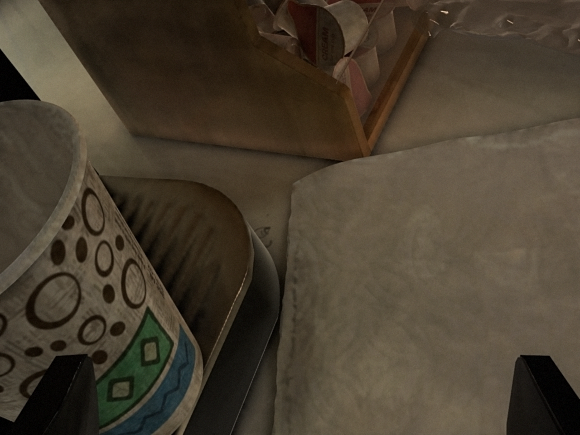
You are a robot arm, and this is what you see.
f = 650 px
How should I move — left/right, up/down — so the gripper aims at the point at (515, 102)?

right: 0.118 meters, up: 0.016 meters

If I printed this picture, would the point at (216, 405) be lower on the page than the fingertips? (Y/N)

Y

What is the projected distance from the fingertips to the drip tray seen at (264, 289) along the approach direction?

roughly 0.136 meters

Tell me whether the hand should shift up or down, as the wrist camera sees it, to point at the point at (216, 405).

down

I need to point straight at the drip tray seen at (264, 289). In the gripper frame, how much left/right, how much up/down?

left: 0.015 meters, down: 0.053 meters

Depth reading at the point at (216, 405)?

roughly 0.263 meters

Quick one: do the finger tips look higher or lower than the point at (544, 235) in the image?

lower

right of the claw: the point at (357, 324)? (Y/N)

Y

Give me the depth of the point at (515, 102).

roughly 0.348 meters

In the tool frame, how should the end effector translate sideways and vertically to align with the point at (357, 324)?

right: 0.026 meters, down: 0.060 meters

